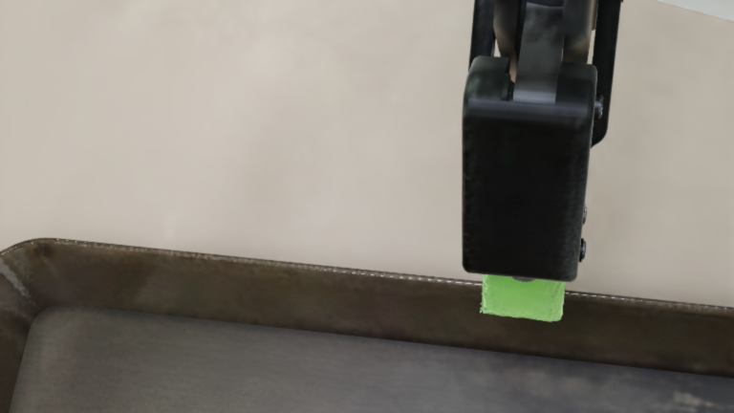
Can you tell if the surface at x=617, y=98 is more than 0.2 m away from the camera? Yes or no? Yes.
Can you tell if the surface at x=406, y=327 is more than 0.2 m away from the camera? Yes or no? Yes.
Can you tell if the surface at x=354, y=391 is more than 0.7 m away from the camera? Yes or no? No.
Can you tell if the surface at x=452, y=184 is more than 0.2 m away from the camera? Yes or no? Yes.
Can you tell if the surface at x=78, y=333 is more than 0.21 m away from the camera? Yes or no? Yes.
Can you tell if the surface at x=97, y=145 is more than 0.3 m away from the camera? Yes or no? Yes.
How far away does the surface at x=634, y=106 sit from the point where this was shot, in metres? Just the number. 0.521
